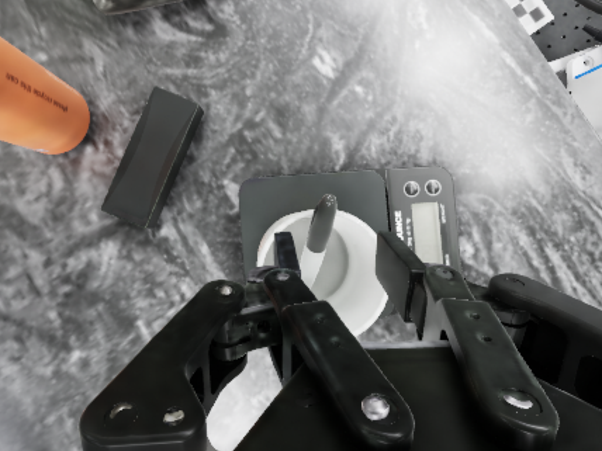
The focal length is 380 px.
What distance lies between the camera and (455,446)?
0.074 meters

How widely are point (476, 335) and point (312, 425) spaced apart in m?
0.043

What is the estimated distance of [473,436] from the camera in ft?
0.249

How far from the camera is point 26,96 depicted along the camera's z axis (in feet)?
0.751

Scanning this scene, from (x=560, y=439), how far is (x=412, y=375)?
0.085ft

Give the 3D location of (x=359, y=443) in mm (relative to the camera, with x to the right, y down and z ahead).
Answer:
(9, 37, 70)

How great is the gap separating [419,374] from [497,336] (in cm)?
2.0

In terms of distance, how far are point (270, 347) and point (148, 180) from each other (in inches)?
9.28

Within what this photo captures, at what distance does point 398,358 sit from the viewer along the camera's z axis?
9.4cm

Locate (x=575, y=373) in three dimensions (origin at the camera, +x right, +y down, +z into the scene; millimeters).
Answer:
(70, 38, 110)

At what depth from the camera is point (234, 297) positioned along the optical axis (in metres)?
0.112

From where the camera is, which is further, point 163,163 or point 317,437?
point 163,163

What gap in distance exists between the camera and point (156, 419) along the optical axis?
0.072 metres

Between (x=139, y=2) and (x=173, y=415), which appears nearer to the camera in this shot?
(x=173, y=415)

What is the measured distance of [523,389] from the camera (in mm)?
78

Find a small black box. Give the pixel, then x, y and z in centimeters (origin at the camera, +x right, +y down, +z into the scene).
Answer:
[168, 134], at (-11.6, -8.0, 31.3)

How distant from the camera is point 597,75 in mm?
522

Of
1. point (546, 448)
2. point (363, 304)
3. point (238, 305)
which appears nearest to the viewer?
point (546, 448)
